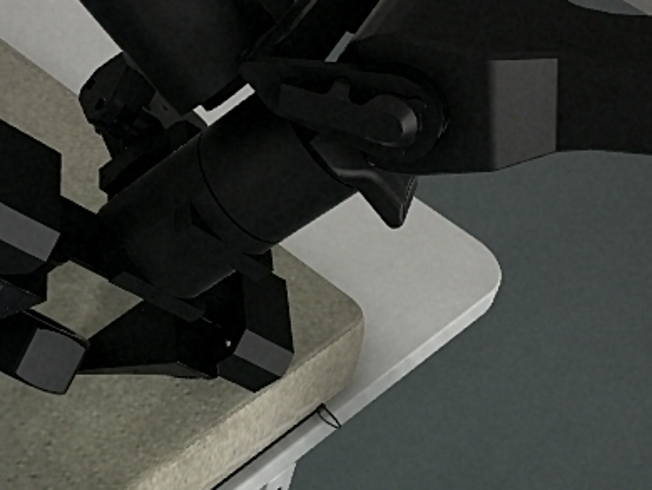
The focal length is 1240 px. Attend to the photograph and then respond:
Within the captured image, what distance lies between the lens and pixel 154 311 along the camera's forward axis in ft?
1.95

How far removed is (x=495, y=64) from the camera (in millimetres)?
422

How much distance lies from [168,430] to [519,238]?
58.65 inches

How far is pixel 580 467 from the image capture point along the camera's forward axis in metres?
1.79

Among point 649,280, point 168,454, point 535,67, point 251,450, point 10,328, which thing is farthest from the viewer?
point 649,280

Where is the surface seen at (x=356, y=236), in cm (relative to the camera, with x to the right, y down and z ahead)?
(2.5, -0.6, 99.9)

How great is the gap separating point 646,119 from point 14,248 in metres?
0.24

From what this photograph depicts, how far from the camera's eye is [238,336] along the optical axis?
0.57 meters

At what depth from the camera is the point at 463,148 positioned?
0.44 metres

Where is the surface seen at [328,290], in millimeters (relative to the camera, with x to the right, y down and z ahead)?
(2, 31, 855)

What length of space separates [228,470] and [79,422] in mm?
110

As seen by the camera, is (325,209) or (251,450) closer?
(325,209)

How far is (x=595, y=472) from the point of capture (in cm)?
178.9

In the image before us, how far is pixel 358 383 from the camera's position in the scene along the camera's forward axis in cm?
87.8

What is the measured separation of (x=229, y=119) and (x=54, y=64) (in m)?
0.63

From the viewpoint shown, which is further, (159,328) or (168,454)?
(168,454)

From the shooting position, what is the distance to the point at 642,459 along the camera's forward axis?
1.83 m

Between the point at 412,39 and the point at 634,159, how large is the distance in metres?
2.06

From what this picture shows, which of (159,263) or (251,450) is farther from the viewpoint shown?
(251,450)

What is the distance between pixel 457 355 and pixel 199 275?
1419mm

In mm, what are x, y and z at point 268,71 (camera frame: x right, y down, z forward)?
(-21, -62, 445)

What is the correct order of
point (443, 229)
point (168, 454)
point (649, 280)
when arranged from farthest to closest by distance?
point (649, 280) → point (443, 229) → point (168, 454)

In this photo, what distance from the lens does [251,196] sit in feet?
1.61
